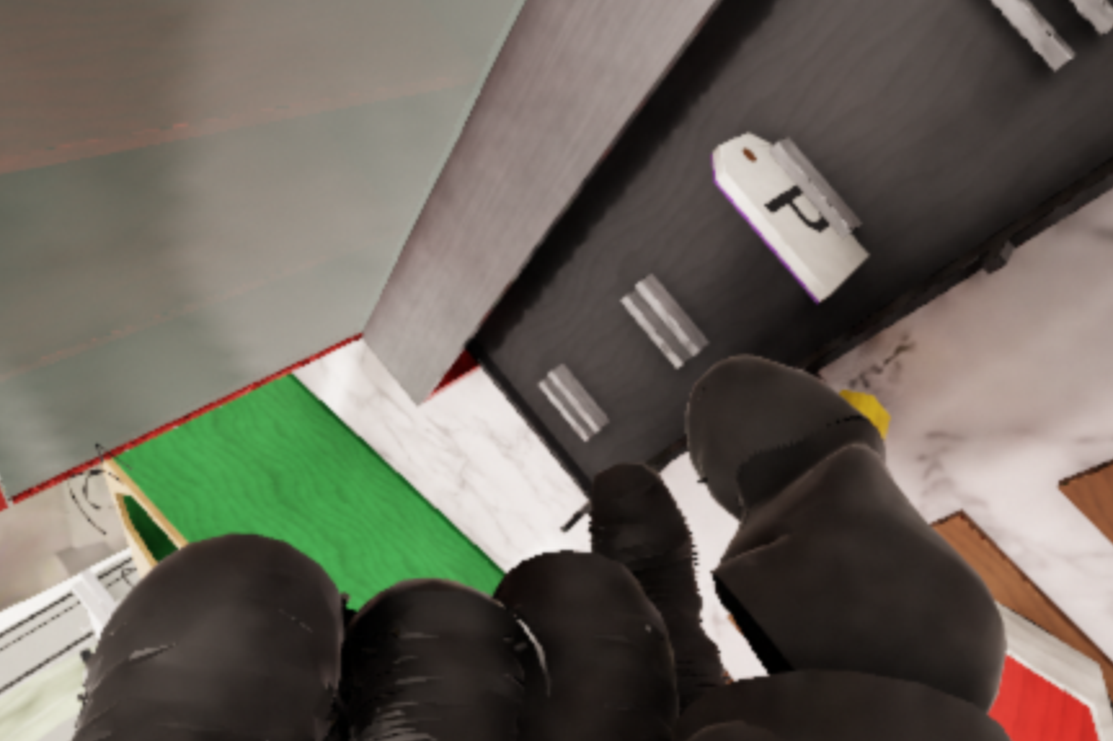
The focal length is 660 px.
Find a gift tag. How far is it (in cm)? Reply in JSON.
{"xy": [760, 171], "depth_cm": 17.6}
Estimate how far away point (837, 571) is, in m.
0.057
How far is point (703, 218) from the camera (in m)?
0.211
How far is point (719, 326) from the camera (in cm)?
22.6
